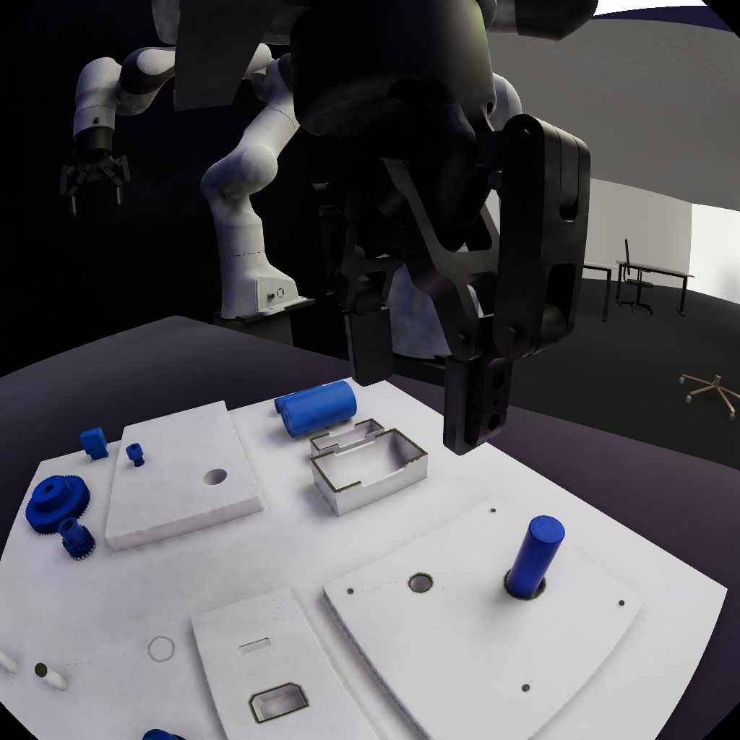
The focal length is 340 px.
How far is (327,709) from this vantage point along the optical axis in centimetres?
7.9

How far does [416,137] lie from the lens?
85mm

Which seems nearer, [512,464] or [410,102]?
[410,102]

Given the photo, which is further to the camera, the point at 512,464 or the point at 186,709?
the point at 512,464

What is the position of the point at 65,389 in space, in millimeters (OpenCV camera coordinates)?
(-504, 32, 408)

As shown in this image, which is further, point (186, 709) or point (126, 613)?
point (126, 613)

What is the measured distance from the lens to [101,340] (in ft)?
2.283

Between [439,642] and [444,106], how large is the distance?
0.185m

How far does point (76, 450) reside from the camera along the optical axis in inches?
10.05

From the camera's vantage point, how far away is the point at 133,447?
0.211m

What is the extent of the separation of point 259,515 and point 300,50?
229 millimetres

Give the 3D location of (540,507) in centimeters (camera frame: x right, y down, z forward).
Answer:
(10.4, 8.4, 17.9)

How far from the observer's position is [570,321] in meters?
0.083

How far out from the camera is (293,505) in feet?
0.652

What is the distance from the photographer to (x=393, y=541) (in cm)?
17.0

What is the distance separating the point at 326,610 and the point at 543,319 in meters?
0.149

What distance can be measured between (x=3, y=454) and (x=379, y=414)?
457 millimetres
